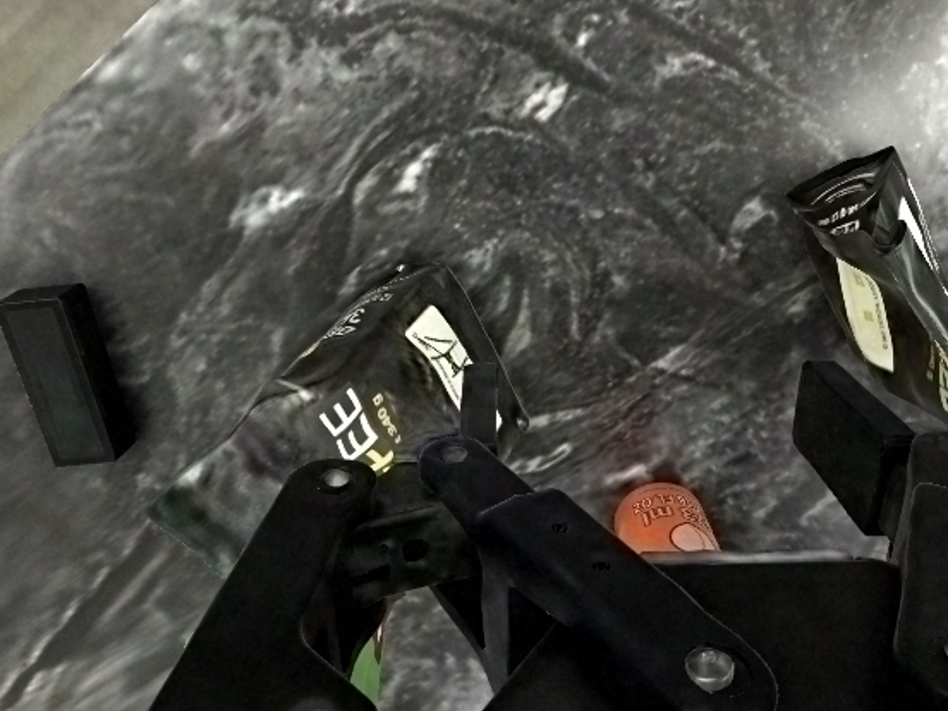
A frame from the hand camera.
1. How much further along its pointing direction must the tool tip go to reach the level of the small black pouch @ (862,215)? Reply in plain English.
Close to 234 mm.
2. Distance-wise, which is closer to the fingertips: the small black box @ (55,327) or the point at (246,467)? Reply in plain English.
That would be the point at (246,467).
3. Robot hand: nearer to the point at (862,188) or to the point at (354,313)? Reply in plain English.
That would be the point at (354,313).
4. Compared with the jaws, is the small black pouch @ (862,215) on the left or the right? Reply in plain English.
right
